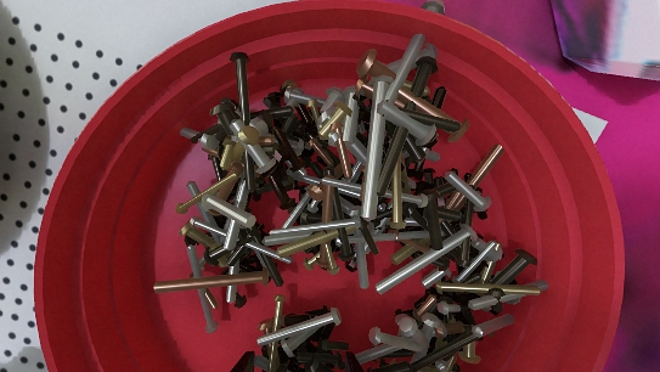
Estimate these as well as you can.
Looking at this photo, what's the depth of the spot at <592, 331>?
2.6 in

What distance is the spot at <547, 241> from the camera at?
2.9 in

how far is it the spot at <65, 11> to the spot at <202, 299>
3.7 in

